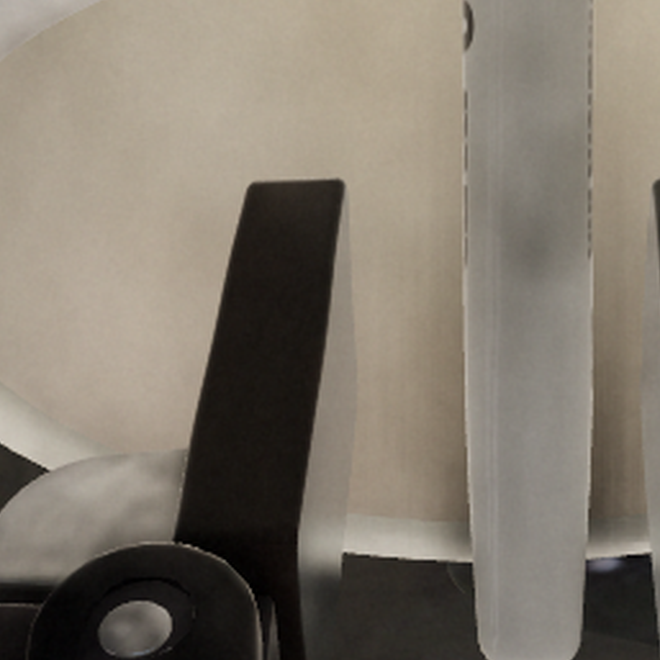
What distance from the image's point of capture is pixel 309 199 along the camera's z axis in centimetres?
13.7

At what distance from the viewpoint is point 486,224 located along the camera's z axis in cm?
15.9

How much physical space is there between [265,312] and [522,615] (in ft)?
0.155

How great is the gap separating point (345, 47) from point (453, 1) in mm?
14

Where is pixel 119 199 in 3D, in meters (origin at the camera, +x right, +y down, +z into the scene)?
(-0.019, -0.012, 0.176)

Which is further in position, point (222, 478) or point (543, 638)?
point (543, 638)

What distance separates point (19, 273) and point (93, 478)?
0.043 m

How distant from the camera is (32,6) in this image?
11.0cm

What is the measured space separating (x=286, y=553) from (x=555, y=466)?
0.052 meters

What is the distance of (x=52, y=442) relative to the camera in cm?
15.9

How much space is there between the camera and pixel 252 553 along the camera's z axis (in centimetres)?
11.3

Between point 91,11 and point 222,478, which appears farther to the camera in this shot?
point 91,11

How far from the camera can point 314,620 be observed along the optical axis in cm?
12.3

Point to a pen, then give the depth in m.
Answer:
(535, 353), 0.159 m

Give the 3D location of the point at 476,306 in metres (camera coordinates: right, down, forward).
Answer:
(0.012, -0.002, 0.161)

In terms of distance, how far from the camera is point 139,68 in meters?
0.184

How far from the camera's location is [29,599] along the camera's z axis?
4.56 inches
